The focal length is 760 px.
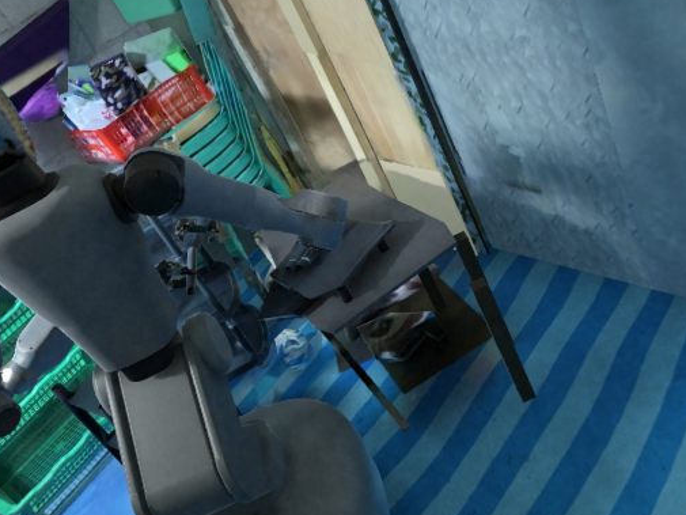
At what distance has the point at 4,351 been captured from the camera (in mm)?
2529

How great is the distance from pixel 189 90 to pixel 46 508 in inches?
55.74

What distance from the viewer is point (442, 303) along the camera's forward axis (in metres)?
2.313

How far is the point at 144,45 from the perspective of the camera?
238.1cm

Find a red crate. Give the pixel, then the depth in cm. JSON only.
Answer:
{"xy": [131, 133], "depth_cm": 240.1}

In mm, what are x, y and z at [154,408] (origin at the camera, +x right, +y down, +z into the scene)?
(-378, 302, 1521)

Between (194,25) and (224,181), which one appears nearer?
(224,181)

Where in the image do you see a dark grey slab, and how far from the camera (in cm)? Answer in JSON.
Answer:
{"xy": [340, 273], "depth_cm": 187.0}

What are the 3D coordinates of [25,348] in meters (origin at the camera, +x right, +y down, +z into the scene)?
(-0.689, 0.198, 1.653)

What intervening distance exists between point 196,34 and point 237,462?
1.500 meters

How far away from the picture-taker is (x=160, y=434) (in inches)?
58.79

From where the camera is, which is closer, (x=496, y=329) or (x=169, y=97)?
(x=496, y=329)

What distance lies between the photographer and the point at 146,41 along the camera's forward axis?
2381 mm

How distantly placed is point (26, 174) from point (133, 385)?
0.480 meters

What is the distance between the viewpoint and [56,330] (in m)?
1.670

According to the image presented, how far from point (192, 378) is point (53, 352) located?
0.372 metres

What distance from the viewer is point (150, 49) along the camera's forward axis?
2391 mm

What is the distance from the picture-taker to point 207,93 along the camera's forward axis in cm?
253.5

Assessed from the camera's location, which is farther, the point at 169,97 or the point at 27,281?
the point at 169,97
